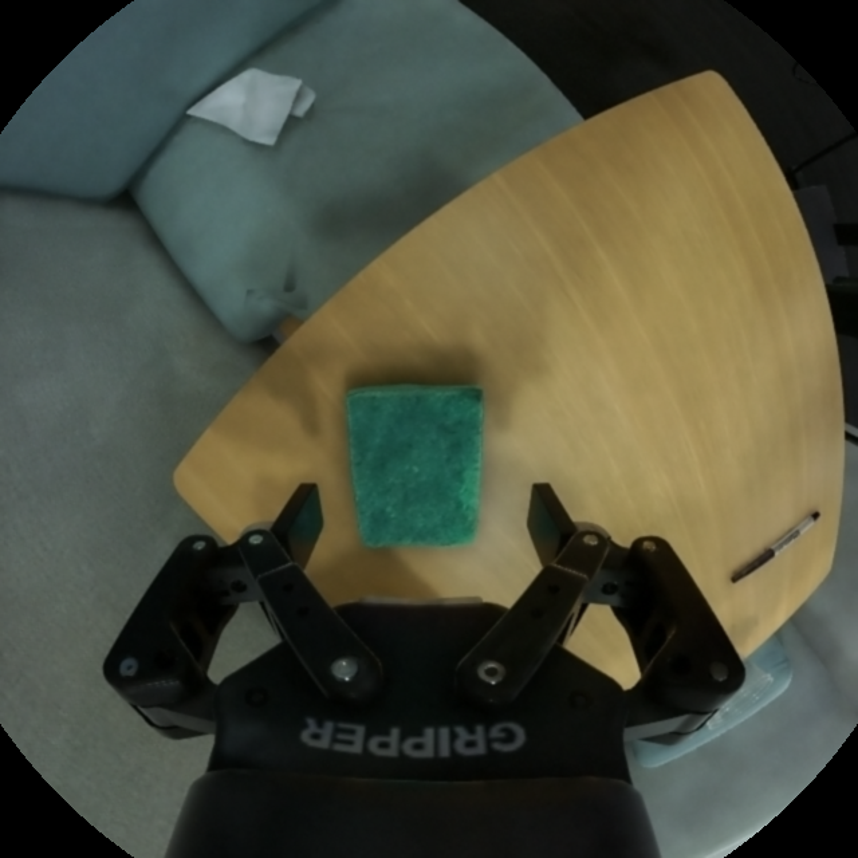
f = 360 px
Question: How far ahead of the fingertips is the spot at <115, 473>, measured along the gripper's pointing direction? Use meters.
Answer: Roughly 0.060 metres.

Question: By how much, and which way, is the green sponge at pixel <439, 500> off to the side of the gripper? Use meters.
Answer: 0.007 metres right or so.

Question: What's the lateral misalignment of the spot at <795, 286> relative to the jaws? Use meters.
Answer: About 0.271 metres right.

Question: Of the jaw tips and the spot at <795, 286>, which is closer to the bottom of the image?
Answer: The jaw tips are nearer the bottom of the image than the spot at <795, 286>.

